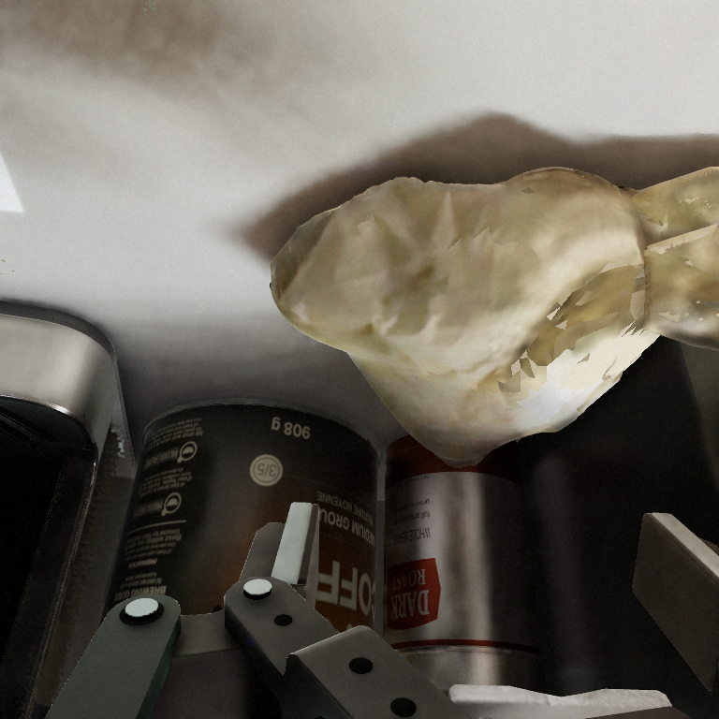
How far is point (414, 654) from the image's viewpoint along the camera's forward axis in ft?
1.04

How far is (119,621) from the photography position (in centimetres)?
10.2

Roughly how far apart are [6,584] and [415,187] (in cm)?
31.6

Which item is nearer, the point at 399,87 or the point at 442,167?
the point at 399,87

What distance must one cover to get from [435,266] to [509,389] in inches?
2.11

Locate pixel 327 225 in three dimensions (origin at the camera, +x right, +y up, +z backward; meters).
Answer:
(-0.011, 0.045, -0.215)

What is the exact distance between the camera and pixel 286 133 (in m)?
0.21

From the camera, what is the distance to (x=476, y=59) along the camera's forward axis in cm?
18.2

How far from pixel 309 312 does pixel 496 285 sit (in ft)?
0.21

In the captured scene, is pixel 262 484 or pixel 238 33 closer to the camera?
pixel 238 33

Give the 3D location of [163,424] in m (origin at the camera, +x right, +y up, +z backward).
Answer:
(-0.115, -0.038, -0.371)

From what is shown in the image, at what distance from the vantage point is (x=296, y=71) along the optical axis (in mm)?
188

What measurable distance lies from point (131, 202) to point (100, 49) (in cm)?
6.1

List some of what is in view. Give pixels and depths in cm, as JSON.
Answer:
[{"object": "crumpled bag", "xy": [555, 294], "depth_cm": 19.0}]

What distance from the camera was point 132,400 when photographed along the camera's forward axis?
0.37m

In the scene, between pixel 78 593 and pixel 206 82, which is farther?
pixel 78 593

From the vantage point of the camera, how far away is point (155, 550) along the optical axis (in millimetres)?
322

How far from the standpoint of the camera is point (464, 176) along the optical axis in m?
0.22
